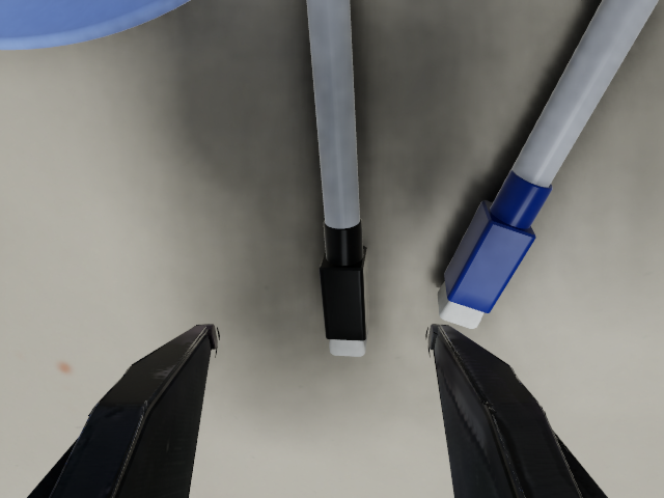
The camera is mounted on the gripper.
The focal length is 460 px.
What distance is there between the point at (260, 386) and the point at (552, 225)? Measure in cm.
10.7 cm

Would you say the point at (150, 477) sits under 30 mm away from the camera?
no

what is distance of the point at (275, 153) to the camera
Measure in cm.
11.5 cm

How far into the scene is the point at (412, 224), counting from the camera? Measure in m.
0.119 m

